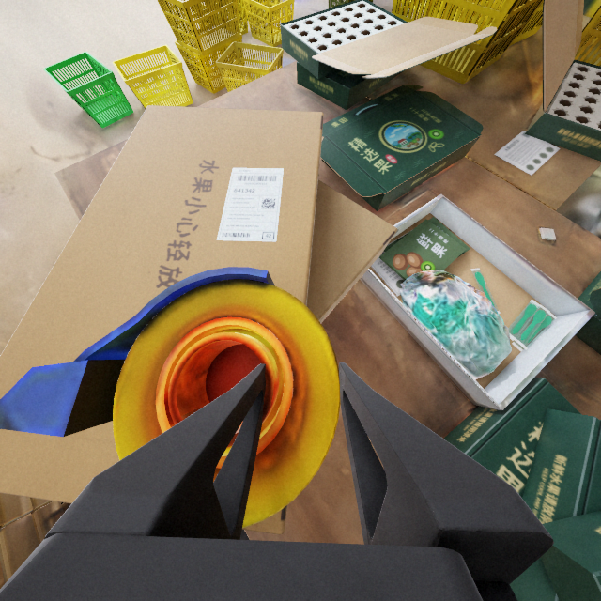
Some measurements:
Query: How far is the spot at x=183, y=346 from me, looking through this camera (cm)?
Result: Its depth is about 11.4 centimetres.
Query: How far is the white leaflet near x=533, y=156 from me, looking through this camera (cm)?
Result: Its depth is about 69.8 centimetres.
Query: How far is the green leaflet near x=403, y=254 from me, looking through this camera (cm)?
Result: Its depth is about 54.5 centimetres.
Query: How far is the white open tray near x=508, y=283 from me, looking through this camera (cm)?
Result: Its depth is about 53.5 centimetres.
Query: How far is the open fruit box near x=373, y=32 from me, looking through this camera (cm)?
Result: Its depth is about 77.3 centimetres.
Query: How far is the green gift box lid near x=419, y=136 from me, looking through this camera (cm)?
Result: Its depth is about 64.2 centimetres.
